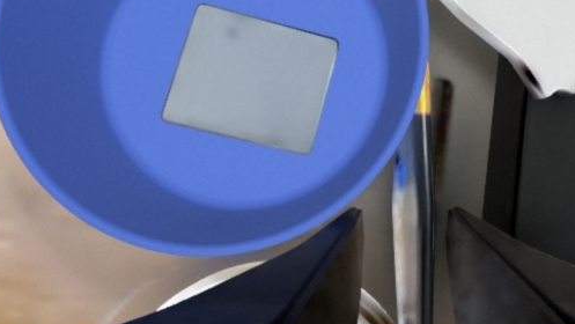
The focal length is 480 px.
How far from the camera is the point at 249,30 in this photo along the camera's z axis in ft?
0.395

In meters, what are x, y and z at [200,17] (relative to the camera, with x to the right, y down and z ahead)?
(-0.020, -0.036, 0.121)

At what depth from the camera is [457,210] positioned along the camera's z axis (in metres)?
0.096

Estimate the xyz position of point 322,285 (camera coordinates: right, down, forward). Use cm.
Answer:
(0.5, 1.4, 5.8)

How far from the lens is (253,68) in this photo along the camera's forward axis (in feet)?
0.395

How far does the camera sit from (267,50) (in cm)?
12.0

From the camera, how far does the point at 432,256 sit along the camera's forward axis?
11.2 cm

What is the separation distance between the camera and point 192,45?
0.122 m

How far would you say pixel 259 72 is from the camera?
4.73 inches

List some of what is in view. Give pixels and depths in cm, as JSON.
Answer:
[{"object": "small grey square", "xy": [245, 60], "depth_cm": 12.1}]

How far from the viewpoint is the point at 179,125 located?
0.122 meters
